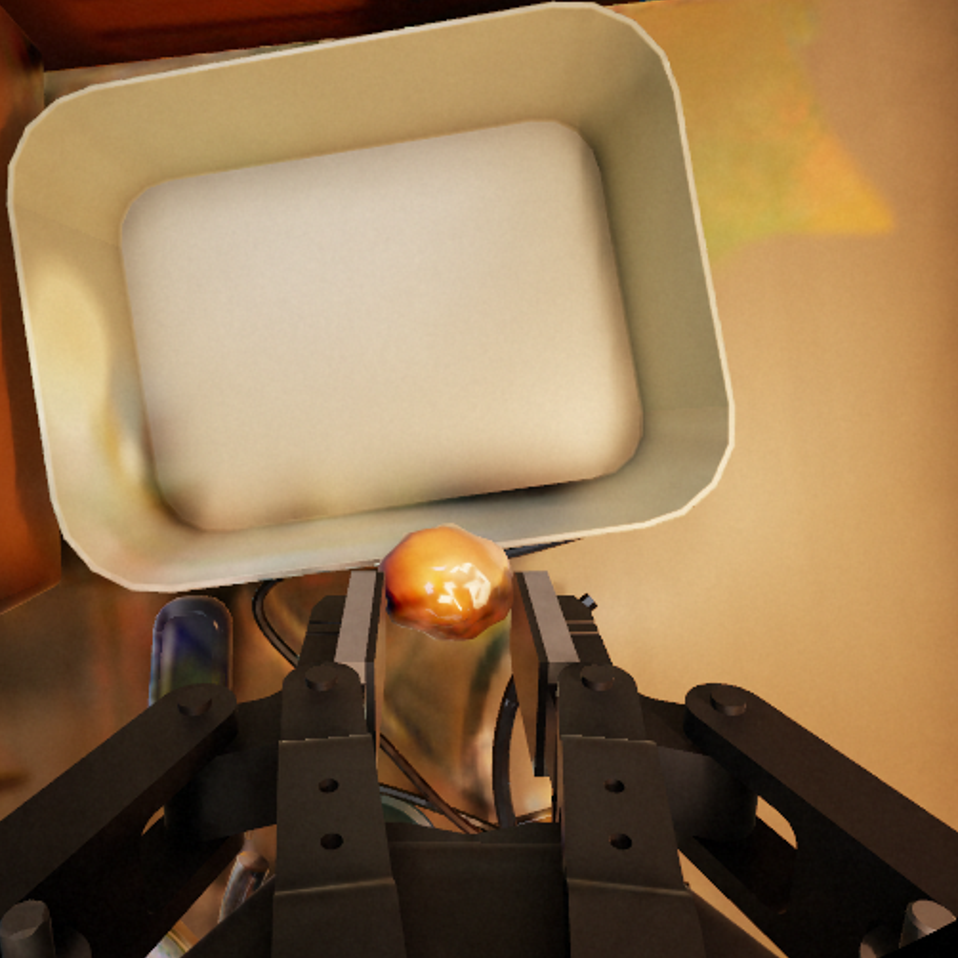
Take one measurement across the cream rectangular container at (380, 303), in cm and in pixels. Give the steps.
True size ≈ 17.1 cm
Endpoints: (30, 366), (705, 246)
Apparent size = √((705 − 30)² + (366 − 246)²) = 686 px
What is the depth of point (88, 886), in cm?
10.1
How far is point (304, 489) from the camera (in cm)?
26.2
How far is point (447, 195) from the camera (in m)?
0.261
